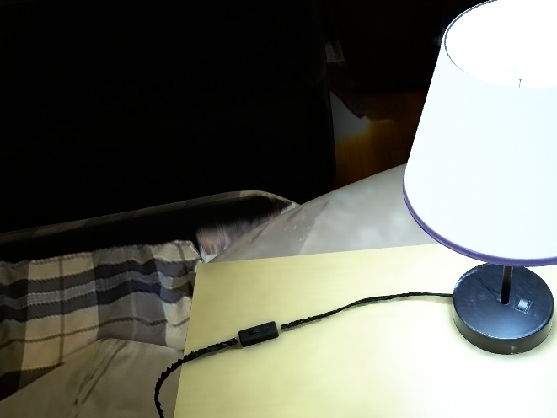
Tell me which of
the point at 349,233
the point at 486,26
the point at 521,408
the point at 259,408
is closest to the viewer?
the point at 486,26

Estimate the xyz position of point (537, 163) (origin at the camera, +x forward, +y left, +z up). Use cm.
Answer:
(61.6, -21.8, 3.8)

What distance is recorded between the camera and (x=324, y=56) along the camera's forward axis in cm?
250.9

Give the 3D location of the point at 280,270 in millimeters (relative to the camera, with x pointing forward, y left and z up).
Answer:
(1037, -2, -88)

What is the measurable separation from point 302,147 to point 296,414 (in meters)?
1.441

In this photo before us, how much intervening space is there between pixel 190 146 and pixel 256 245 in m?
0.780

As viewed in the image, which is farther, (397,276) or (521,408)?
(397,276)

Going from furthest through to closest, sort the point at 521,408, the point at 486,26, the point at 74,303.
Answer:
the point at 74,303, the point at 521,408, the point at 486,26

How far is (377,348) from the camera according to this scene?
3.006 feet

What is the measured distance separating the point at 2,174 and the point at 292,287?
159.6cm

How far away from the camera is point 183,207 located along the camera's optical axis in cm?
167.3

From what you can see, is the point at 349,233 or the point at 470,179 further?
the point at 349,233

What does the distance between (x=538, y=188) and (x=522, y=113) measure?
0.073 m

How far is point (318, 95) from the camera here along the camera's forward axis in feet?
7.299

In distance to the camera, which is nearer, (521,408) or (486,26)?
(486,26)

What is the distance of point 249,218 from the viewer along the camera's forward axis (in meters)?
1.640

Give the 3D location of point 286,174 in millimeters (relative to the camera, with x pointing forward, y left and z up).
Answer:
(2314, -24, 108)

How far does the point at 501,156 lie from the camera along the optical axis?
621 millimetres

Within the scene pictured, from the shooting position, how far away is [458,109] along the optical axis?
62.9cm

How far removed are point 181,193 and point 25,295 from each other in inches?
33.49

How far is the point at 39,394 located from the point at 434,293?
34.85 inches

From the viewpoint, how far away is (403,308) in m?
0.953

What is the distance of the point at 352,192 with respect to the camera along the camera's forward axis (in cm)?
158.0
